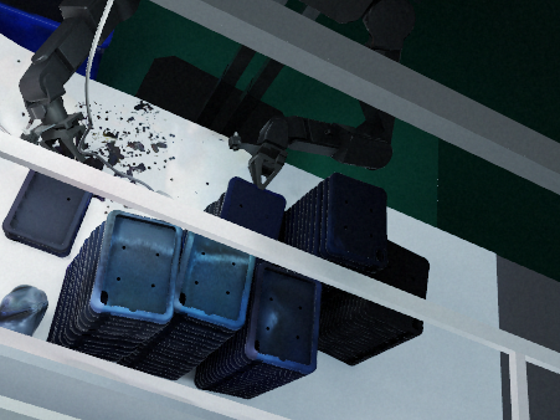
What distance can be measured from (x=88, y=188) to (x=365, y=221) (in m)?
0.63

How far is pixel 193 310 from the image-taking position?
1.19 meters

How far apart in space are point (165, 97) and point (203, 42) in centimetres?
66.3

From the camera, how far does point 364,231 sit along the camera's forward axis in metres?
1.41

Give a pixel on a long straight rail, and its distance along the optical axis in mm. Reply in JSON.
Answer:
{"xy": [196, 219], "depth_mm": 1123}

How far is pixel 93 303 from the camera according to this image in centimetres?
111.5

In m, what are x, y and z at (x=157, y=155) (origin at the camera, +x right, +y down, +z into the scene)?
(-0.321, -0.141, 1.665)

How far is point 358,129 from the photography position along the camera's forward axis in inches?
68.92

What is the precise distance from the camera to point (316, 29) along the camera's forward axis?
81.9 centimetres

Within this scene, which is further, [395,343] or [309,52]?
[395,343]

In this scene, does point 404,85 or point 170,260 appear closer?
point 404,85

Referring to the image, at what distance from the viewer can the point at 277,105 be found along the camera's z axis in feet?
9.67

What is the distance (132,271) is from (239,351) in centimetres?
25.9

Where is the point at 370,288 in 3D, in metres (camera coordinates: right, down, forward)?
(0.170, 0.148, 1.222)

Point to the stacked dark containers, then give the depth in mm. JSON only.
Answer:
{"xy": [224, 364], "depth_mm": 1307}

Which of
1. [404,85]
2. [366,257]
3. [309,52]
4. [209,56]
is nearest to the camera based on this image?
[309,52]

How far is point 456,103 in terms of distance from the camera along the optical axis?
876 millimetres

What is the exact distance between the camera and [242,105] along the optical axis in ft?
6.93

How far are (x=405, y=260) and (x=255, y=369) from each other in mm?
463
